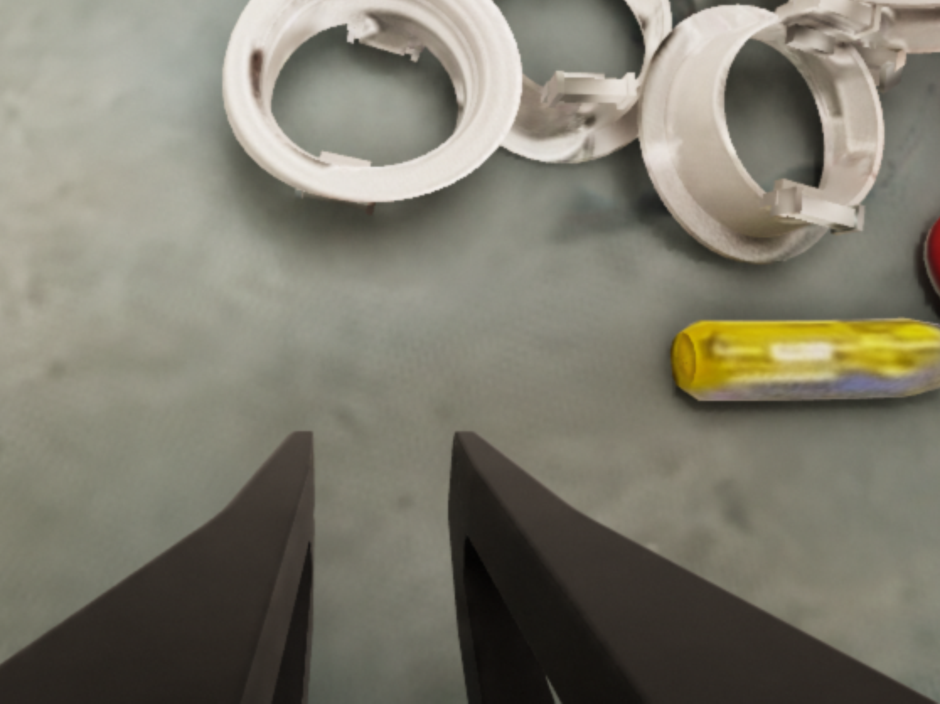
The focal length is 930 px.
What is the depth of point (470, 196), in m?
0.225
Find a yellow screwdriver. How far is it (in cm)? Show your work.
Location: (706, 369)
Opposite edges: (825, 320), (826, 399)
Apparent size = sqrt((826 - 825)^2 + (399 - 320)^2) = 79 px
Actual size ≈ 1.8 cm
Depth = focal length * actual size / apparent size = 930 * 1.8 / 79 = 21.2 cm
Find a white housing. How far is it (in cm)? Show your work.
Location: (684, 103)
Opposite edges: (759, 8), (763, 264)
Apparent size = sqrt((763 - 759)^2 + (264 - 8)^2) = 256 px
Actual size ≈ 6.1 cm
Depth = focal length * actual size / apparent size = 930 * 6.1 / 256 = 22.2 cm
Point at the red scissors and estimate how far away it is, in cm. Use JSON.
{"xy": [939, 256], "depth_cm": 22.5}
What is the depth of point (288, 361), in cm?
21.3
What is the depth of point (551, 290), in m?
0.222
